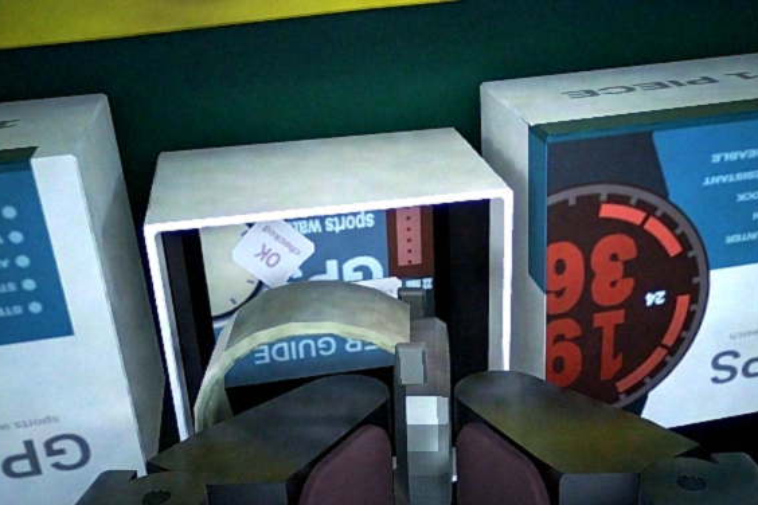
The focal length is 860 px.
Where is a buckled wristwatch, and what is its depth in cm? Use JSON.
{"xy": [313, 310], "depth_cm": 18.3}
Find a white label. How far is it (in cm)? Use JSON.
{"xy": [270, 250], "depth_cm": 27.8}
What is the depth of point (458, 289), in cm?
28.8
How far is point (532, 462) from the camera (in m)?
0.163
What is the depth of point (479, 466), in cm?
17.7
